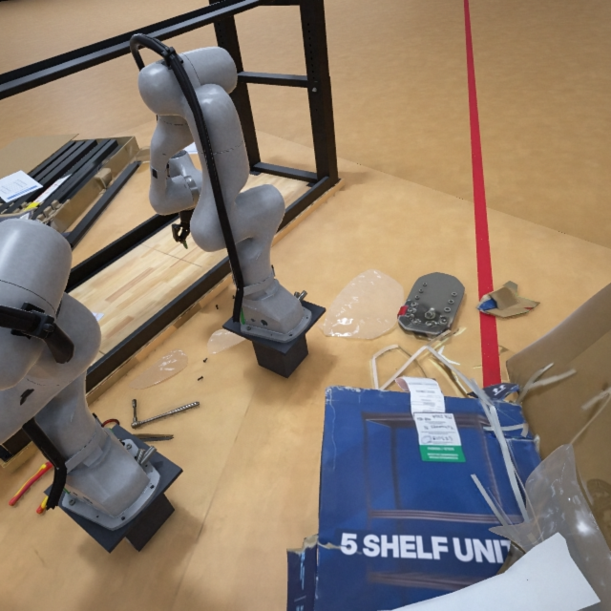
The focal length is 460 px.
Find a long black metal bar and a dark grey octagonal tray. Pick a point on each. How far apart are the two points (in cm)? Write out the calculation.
Long black metal bar: pixel (54, 72), depth ~ 121.9 cm
Dark grey octagonal tray: pixel (424, 322), depth ~ 151.9 cm
Difference in the image plane ~ 124.4 cm
Depth difference = 151.9 - 121.9 = 30.0 cm
Straight-line distance = sqrt(difference in the image plane**2 + depth difference**2) = sqrt(124.4**2 + 30.0**2) = 128.0 cm
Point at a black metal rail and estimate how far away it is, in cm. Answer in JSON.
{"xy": [90, 219], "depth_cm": 236.5}
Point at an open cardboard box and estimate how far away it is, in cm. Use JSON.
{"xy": [132, 147], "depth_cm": 297.3}
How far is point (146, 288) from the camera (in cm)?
183.6
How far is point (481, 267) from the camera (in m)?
1.74
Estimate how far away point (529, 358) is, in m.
1.26
